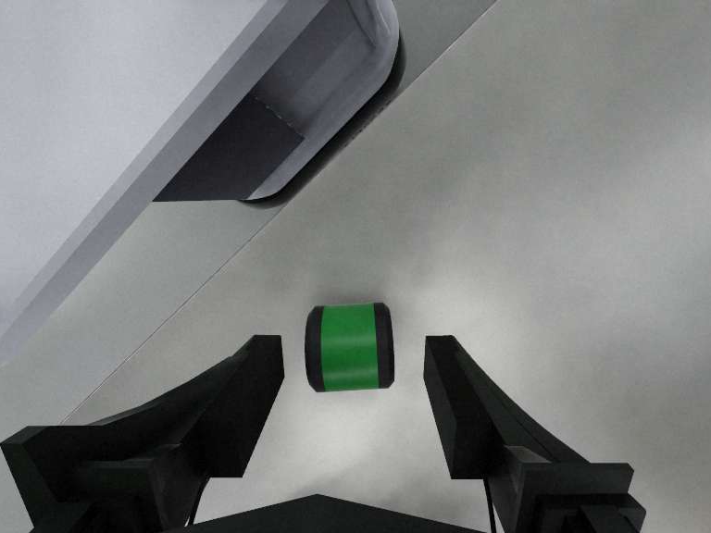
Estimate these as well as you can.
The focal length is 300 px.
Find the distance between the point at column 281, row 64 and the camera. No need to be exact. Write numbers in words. Fourteen inches
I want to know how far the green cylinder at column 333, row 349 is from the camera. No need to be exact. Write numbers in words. Five inches
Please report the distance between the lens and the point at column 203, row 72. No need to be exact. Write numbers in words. Seven inches
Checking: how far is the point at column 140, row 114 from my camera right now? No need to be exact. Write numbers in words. Seven inches
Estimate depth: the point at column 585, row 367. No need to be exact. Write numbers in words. Six inches
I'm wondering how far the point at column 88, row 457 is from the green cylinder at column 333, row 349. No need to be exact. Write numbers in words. Three inches
